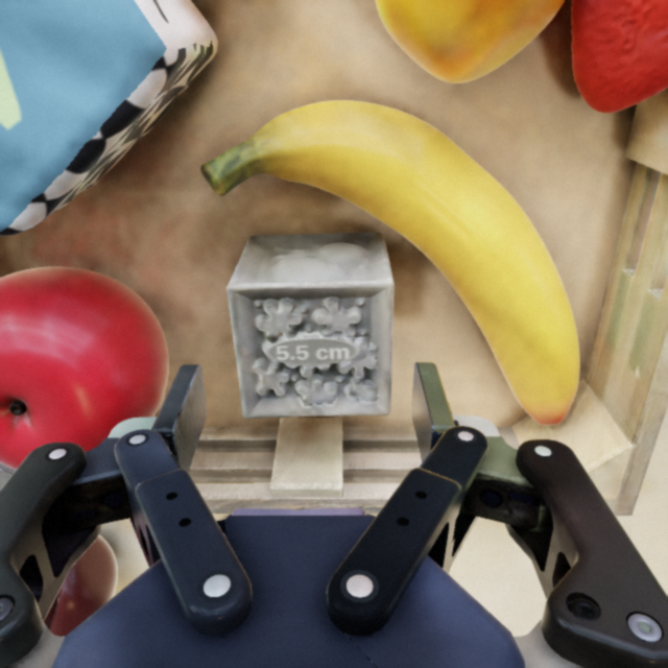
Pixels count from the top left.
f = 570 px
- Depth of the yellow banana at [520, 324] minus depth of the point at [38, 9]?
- roughly 3.3 inches
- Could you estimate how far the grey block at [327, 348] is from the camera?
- roughly 7.8 inches
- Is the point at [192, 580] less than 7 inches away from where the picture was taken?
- yes
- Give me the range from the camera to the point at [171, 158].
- roughly 8.6 inches
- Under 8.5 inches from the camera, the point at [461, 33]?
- yes
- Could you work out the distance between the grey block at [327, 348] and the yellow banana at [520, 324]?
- roughly 2.9 inches
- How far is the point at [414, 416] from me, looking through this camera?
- roughly 7.5 inches
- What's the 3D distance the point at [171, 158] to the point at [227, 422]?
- roughly 4.9 inches
